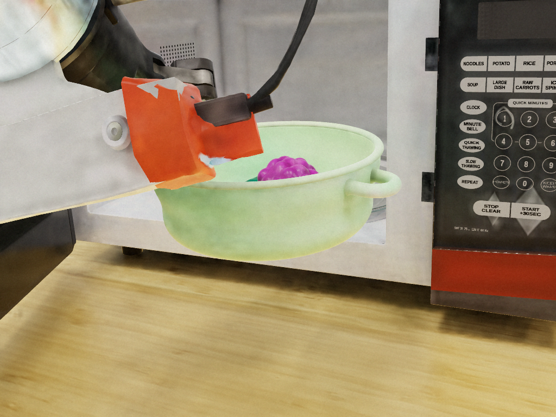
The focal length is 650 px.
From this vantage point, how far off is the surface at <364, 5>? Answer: 78.6 centimetres.
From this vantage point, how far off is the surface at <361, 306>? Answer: 56.3 centimetres.
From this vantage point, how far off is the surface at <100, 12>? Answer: 28.7 centimetres.
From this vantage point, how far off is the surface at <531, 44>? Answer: 42.4 centimetres.
